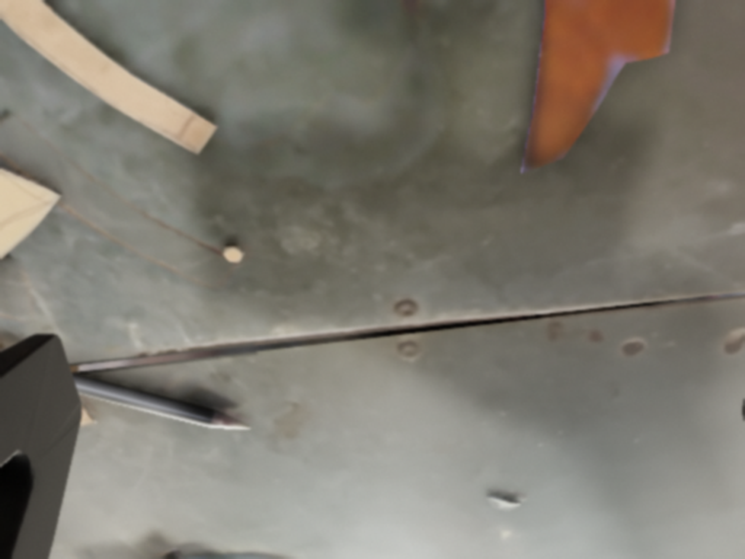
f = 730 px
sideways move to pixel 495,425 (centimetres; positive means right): 5
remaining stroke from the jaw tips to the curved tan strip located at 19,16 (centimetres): 14
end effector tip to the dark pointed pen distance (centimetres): 23
